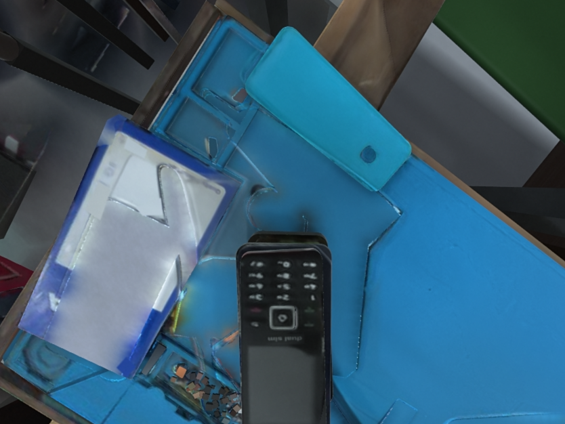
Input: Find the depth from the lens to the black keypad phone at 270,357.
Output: 198 mm
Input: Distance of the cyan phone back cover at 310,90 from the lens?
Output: 234 mm
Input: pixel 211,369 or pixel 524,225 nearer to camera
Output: pixel 211,369
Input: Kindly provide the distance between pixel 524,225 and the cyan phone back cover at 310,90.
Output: 544 mm
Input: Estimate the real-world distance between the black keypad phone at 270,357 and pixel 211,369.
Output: 90 mm
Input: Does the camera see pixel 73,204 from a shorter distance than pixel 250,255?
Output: no
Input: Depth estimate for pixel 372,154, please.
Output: 244 mm
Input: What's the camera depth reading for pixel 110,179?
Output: 244 mm
